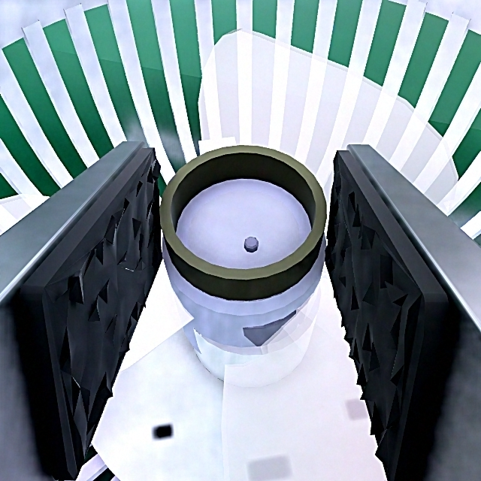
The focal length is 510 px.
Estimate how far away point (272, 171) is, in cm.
9.6
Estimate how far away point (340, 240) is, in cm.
7.8
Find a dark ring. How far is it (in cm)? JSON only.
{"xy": [262, 158], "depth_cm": 9.4}
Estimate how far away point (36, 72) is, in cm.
18.6
